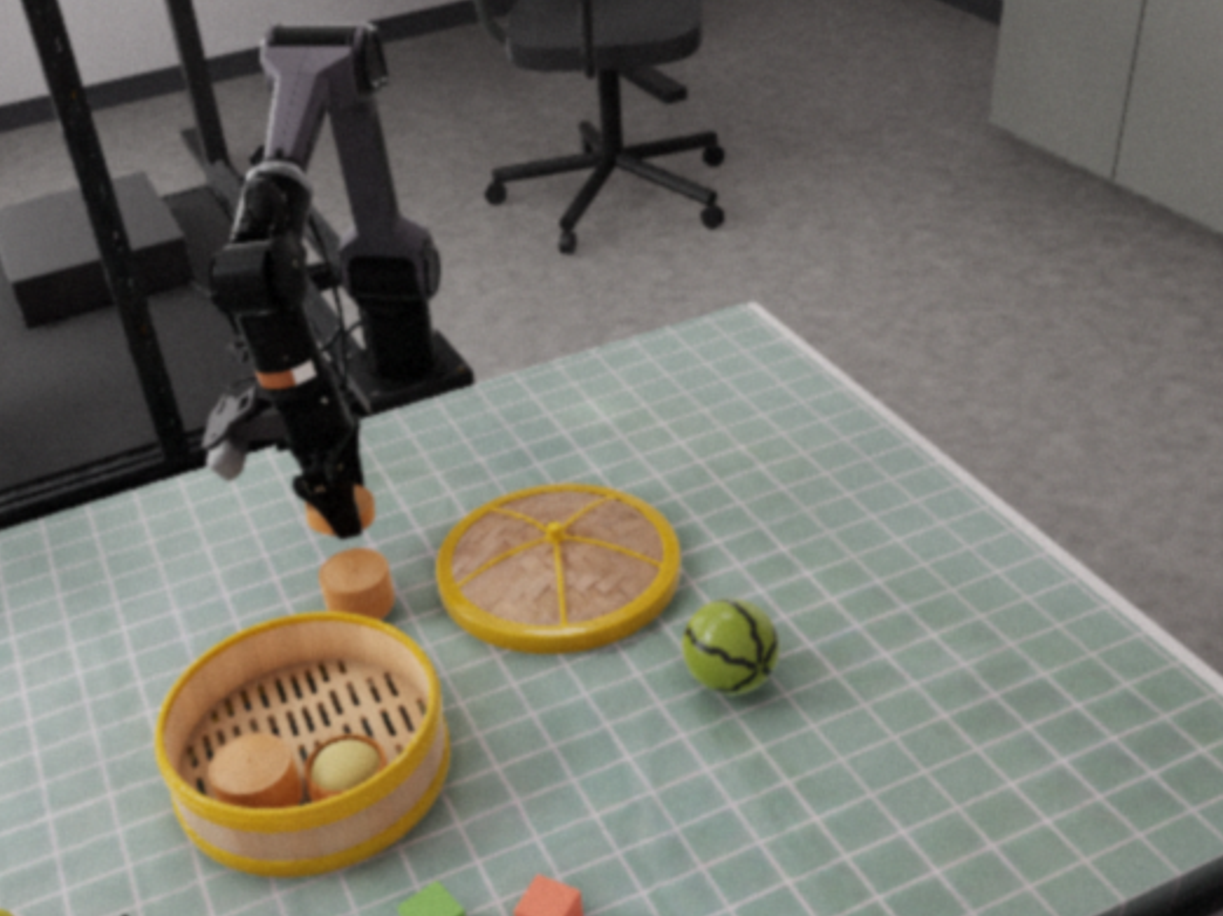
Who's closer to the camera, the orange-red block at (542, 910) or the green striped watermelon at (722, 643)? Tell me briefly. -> It's the orange-red block.
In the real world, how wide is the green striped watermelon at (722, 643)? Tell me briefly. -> Something like 7.5 cm.
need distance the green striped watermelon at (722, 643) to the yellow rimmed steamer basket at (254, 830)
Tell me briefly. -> Somewhere around 37.6 cm.
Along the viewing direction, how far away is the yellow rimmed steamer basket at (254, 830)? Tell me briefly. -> It's 98.0 cm away.
